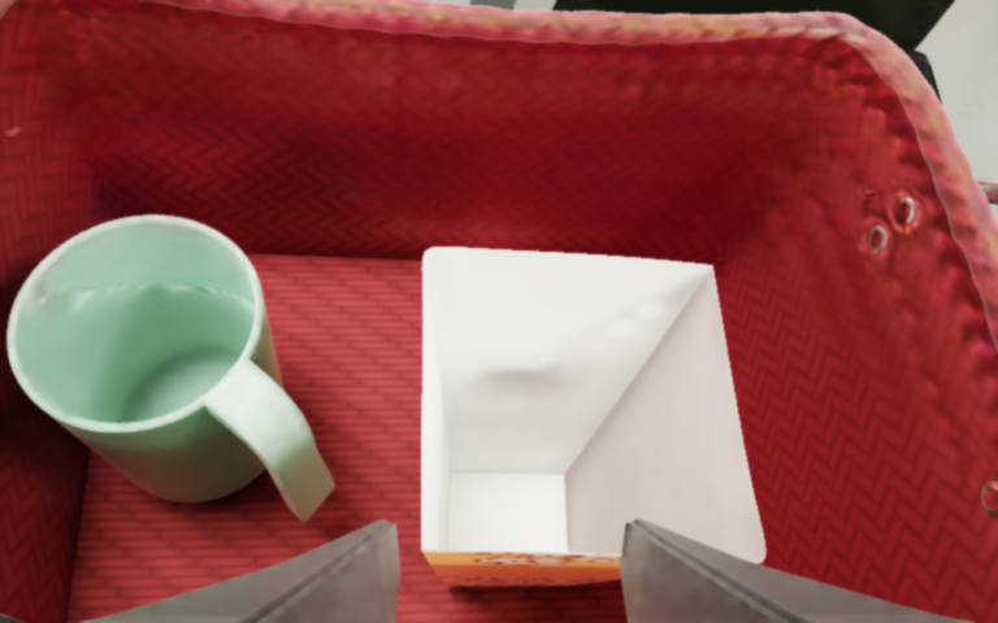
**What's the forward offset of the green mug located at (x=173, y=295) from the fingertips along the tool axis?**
Roughly 21.0 cm

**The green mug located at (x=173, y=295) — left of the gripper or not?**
Yes

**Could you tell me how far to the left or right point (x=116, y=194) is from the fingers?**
Left 18.9 cm

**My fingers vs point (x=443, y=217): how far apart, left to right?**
Left 3.0 cm

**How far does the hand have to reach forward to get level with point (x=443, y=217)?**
Roughly 28.5 cm

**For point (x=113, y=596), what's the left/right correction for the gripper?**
Left 16.8 cm

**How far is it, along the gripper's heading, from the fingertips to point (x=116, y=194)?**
Roughly 27.3 cm

